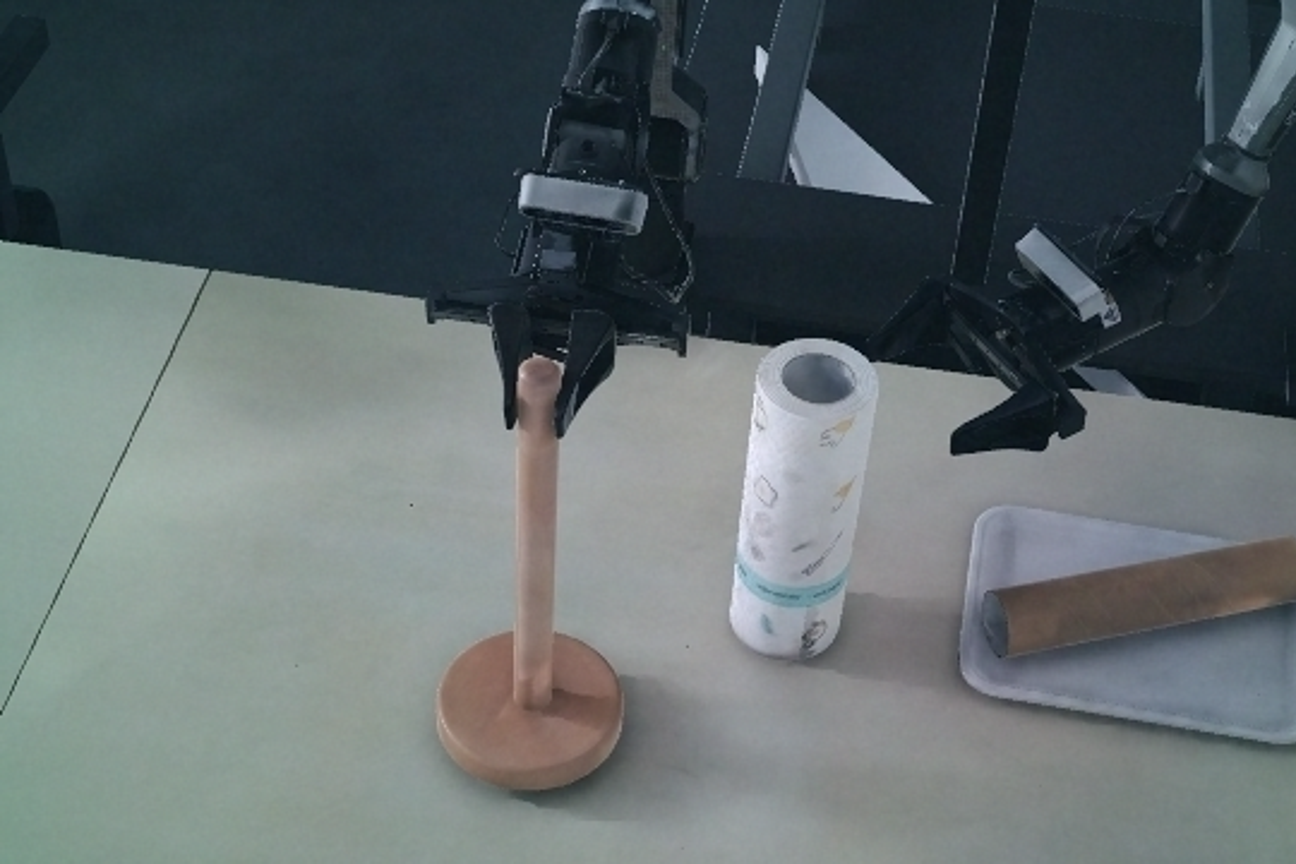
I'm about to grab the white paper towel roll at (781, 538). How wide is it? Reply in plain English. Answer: Something like 0.08 meters.
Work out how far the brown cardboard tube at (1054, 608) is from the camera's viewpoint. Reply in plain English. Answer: About 1.57 meters from the camera.
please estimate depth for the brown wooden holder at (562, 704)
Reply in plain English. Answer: The camera is 1.50 meters from the brown wooden holder at (562, 704).
